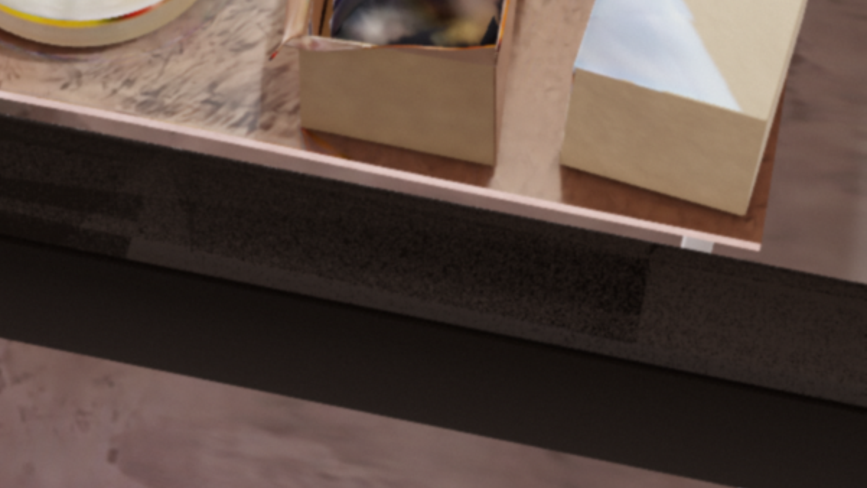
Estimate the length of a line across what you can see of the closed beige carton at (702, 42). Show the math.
Real span ~ 25.6 cm
Opposite edges: (591, 10), (788, 67)
Apparent span = sqrt((788 - 591)**2 + (67 - 10)**2) = 205 px
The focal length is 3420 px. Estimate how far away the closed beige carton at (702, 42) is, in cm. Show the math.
Distance = focal length * real span / apparent span = 3420 * 25.6 / 205 = 427.1 cm
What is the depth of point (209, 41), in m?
4.55
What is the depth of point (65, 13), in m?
4.50
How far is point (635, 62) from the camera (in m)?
4.27
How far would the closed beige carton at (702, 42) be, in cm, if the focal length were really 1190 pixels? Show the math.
Distance = focal length * real span / apparent span = 1190 * 25.6 / 205 = 148.6 cm
